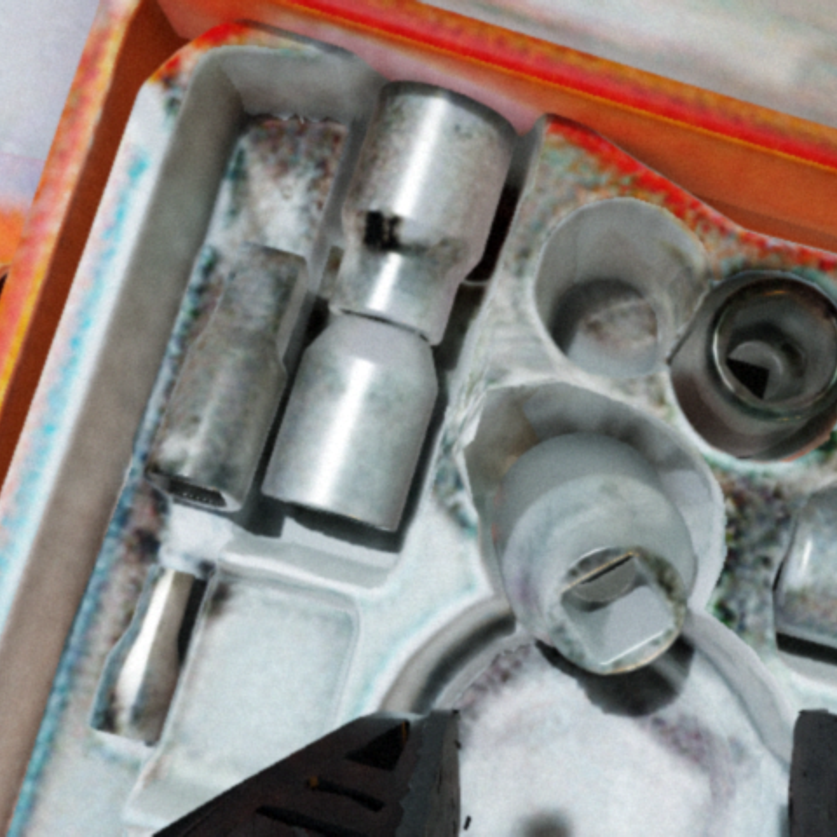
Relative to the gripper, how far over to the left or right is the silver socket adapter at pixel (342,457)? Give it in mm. left 23
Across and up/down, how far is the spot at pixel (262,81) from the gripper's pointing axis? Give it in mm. left 32 / up 26
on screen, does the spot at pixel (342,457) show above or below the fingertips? above
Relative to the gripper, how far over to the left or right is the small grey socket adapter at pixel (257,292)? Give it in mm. left 31
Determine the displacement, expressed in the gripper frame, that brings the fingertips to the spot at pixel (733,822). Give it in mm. right 13 / down 38 / forward 35
